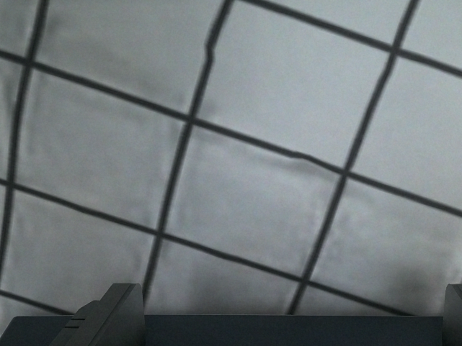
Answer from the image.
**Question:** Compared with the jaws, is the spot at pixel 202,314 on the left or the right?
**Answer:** Should be left.

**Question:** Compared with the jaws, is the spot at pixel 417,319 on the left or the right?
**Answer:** Should be right.

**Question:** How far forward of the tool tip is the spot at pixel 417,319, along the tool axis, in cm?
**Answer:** 0.8 cm ahead.

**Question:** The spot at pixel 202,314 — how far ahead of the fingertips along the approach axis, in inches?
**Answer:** Roughly 0.4 in.

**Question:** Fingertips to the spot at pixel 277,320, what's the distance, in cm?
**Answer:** Estimated at 1.2 cm.

